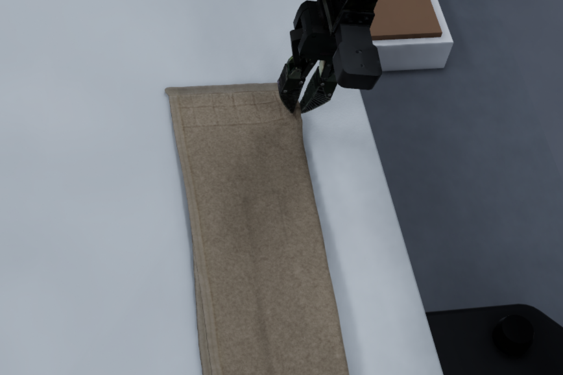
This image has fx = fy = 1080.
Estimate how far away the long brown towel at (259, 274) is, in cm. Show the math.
True span ≈ 16.5 cm
Opposite edges: (194, 283), (328, 266)
Span in pixels = √((328 - 194)² + (283 - 266)²) = 135 px
Distance from the camera = focal length · true span / span in pixels = 1080 · 16.5 / 135 = 132.0 cm
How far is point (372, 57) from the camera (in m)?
1.250
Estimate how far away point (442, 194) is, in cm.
245.8
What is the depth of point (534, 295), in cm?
233.1
